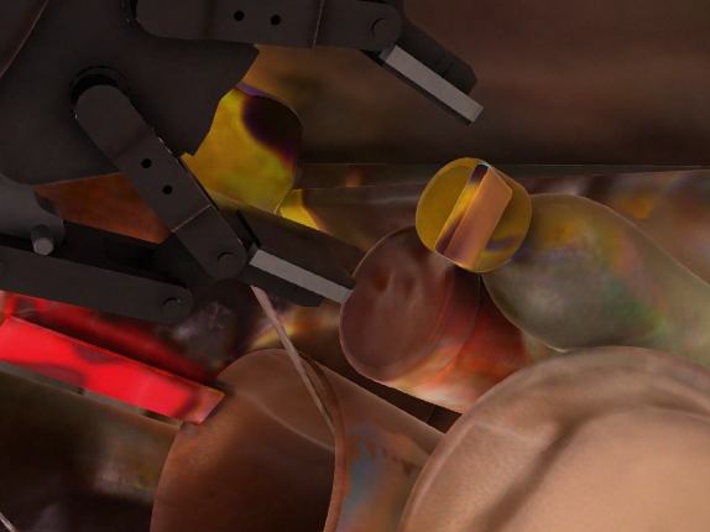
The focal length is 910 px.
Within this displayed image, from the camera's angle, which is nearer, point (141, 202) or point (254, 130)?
point (141, 202)

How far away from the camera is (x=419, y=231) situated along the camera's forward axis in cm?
28.8

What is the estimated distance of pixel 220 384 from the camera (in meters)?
0.408

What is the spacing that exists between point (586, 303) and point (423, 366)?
69 millimetres

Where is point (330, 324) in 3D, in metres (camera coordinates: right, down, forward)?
(-0.011, 0.028, 0.427)

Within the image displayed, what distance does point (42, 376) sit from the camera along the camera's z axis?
89.9 centimetres

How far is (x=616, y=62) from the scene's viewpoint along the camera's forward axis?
370mm

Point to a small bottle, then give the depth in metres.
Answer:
(525, 262), 0.288 metres

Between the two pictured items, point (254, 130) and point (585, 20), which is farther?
point (254, 130)

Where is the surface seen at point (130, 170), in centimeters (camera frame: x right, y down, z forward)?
(-5.3, -2.3, 21.3)

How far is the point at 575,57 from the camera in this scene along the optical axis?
0.378 meters

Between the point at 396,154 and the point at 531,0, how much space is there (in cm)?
26.4

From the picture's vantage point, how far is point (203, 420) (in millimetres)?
409

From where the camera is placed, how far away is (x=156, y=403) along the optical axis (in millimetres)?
395

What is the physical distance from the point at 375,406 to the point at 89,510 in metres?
0.192

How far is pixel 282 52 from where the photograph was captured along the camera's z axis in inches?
19.44

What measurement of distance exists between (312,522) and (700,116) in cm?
26.1

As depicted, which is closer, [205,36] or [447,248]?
[205,36]
